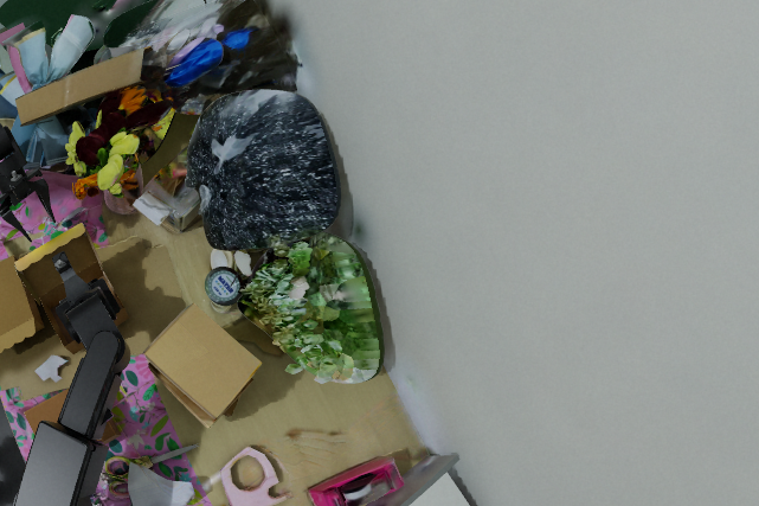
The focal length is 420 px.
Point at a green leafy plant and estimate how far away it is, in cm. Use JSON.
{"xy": [338, 303], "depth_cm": 74.5}
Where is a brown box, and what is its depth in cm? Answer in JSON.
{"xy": [186, 356], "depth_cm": 57.6}
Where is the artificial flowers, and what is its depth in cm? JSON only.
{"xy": [115, 98], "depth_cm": 67.5}
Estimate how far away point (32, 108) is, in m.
0.585
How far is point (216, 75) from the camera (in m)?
0.793
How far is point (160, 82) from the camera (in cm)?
75.4
